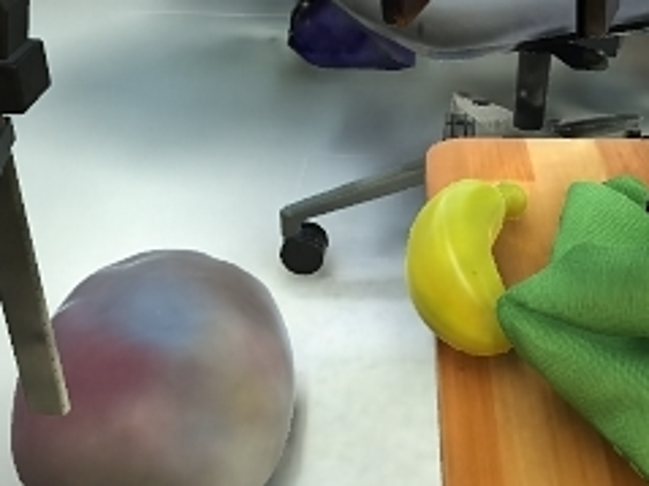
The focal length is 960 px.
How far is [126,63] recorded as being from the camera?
2033mm

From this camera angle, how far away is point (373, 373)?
3.847 feet

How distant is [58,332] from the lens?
1.03 m

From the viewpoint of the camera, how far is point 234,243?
4.701 ft

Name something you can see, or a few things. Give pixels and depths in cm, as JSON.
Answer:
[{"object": "yellow banana", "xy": [452, 221], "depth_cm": 31.3}, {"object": "bag", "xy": [156, 457], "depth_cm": 91.7}]

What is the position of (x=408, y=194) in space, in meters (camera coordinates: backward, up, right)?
(-1.544, 0.079, 0.138)

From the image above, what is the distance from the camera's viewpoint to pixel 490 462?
0.27 metres

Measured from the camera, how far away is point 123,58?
2059 mm

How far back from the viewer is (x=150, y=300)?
1048mm

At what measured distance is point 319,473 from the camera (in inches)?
40.77

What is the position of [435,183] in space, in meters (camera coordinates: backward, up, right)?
(-0.402, 0.025, 0.048)
